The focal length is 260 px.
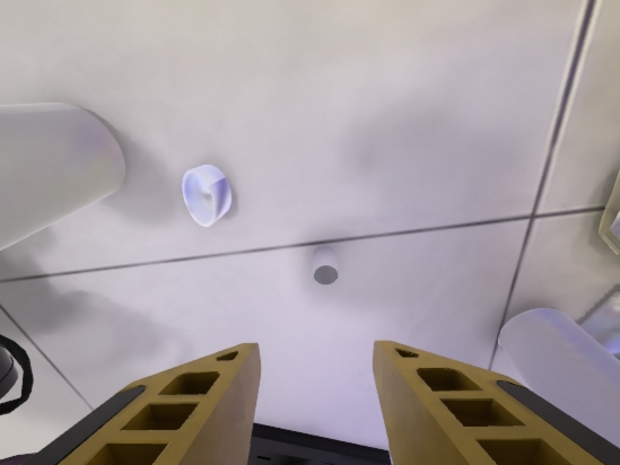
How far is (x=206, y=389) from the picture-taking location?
0.227 ft

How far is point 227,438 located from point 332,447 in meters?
0.299

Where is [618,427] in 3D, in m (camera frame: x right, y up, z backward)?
(0.156, -0.099, -0.133)

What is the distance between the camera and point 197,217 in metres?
0.151

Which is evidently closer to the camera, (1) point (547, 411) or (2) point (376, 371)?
(1) point (547, 411)

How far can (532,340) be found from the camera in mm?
185

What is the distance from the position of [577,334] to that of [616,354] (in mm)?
76

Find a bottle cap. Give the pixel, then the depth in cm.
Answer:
(202,187), 15.8 cm

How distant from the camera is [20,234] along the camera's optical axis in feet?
0.328

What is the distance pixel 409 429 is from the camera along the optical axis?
0.061 m

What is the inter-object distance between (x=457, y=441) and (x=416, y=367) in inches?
0.98

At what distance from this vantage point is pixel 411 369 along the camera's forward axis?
6.6 cm

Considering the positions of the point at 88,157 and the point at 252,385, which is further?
the point at 88,157

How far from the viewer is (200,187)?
0.158 meters

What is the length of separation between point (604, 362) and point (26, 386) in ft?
1.102

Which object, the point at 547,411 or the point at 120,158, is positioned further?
the point at 120,158

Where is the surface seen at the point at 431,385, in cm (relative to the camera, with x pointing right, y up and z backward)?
(3.2, -4.1, -6.9)

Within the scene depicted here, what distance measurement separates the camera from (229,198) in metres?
0.160
